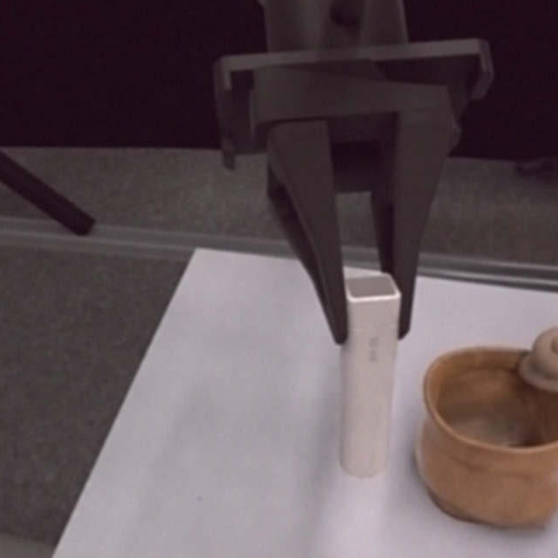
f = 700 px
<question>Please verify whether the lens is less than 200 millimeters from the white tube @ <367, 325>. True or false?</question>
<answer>False.</answer>
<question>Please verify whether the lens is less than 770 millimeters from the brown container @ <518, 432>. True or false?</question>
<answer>True.</answer>
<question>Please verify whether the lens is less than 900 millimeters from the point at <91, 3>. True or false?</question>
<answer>False.</answer>
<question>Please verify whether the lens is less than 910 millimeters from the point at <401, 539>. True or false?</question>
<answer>True.</answer>
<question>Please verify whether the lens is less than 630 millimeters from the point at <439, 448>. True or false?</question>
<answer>True.</answer>
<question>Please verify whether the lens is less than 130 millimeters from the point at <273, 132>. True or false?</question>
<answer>False.</answer>
